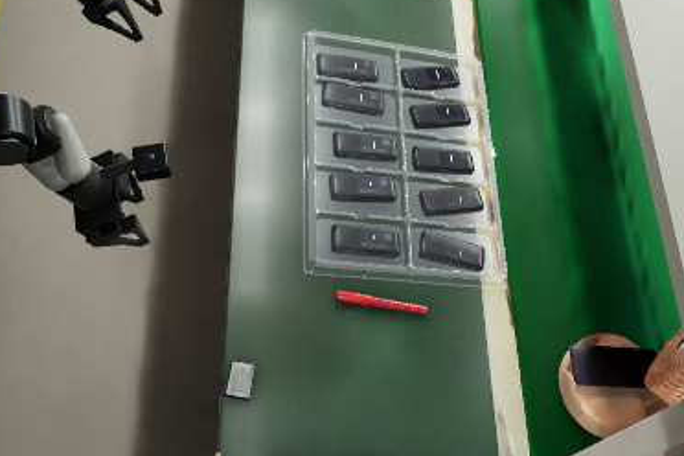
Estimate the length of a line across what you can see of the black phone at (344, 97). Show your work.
Physical span ≈ 10.7 cm
Endpoints: (322, 94), (384, 104)
Apparent span = √((384 - 322)² + (104 - 94)²) = 63 px
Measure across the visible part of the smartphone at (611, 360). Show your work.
Physical span ≈ 6.6 cm
Endpoints: (610, 386), (612, 345)
Apparent span = √((612 - 610)² + (386 - 345)²) = 41 px
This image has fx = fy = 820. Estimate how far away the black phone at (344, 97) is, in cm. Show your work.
Depth = focal length × physical span / apparent span = 820 × 10.7 / 63 = 139.3 cm
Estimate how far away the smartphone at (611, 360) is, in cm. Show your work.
Depth = focal length × physical span / apparent span = 820 × 6.6 / 41 = 132.0 cm
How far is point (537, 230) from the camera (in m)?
1.38
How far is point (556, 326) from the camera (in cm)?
130.4
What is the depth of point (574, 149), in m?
1.50
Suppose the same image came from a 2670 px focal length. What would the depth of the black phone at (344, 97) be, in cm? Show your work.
Depth = focal length × physical span / apparent span = 2670 × 10.7 / 63 = 453.5 cm
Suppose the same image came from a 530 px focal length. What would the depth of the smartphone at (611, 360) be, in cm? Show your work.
Depth = focal length × physical span / apparent span = 530 × 6.6 / 41 = 85.3 cm
